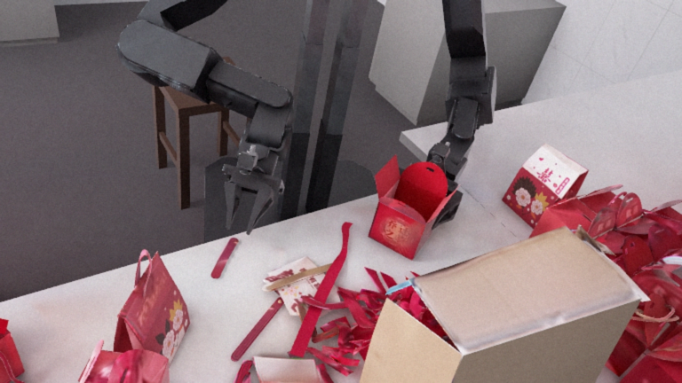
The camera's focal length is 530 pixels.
Order the point at x=124, y=143 and the red gift bag at x=153, y=314 by distance to the camera: which is closest? Tell me briefly.
Answer: Looks like the red gift bag at x=153, y=314.
Estimate the camera's range to the red white floral box at x=559, y=178. Tell me briefly.
Answer: 102.9 centimetres.
Is the brown cardboard carton at x=484, y=309 more than 140 centimetres from where the picture was taken?
Answer: No.
From the camera, how far is the dark red strap at x=233, y=240? Tell me briefly.
Answer: 91.5 centimetres or so.
quick q: the point at x=434, y=33 under 120 centimetres from the cam?
Answer: No.
Depth estimate for the red gift box at x=419, y=191, please. Tell me briefly.
Answer: 98.8 centimetres, roughly.
Between the red white floral box at x=559, y=178 and the red gift bag at x=153, y=314, how far is it? Tell me briefly.
Answer: Roughly 77.7 centimetres.
